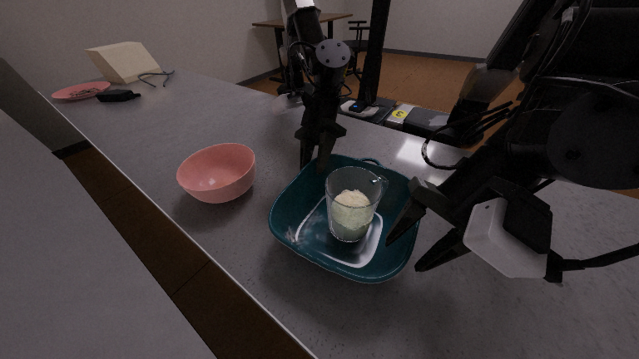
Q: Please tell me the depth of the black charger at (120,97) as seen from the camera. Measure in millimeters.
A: 800
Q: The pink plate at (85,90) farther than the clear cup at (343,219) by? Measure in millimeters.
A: 617
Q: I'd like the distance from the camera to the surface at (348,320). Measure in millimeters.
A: 260
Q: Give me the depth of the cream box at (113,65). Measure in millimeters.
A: 928
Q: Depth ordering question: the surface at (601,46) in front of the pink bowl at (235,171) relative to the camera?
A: Yep
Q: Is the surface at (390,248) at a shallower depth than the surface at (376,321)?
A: Nope
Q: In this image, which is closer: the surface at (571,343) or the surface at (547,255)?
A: surface at (547,255)
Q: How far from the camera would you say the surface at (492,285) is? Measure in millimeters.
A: 285
